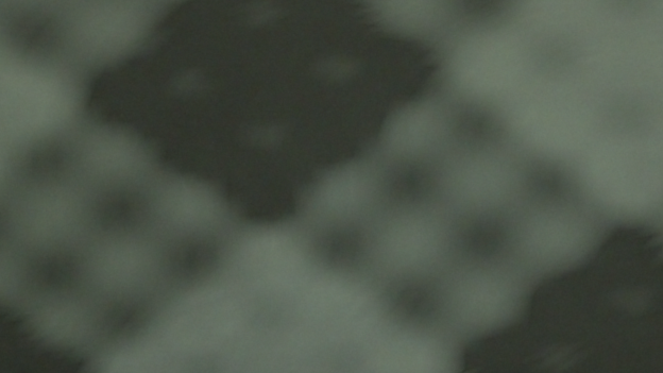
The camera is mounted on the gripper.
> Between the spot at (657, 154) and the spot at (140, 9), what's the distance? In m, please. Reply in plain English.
The actual distance between the spot at (657, 154) and the spot at (140, 9) is close to 0.048 m.
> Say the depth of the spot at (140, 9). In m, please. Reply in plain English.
Measured from the camera, the spot at (140, 9) is 0.075 m away.
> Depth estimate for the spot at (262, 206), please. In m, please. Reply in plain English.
The z-distance from the camera to the spot at (262, 206) is 0.080 m.
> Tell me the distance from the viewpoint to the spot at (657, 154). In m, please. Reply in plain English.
Looking through the camera, the spot at (657, 154) is about 0.085 m away.
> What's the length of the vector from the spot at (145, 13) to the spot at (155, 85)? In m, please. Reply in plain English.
The distance separating the spot at (145, 13) and the spot at (155, 85) is roughly 0.006 m.
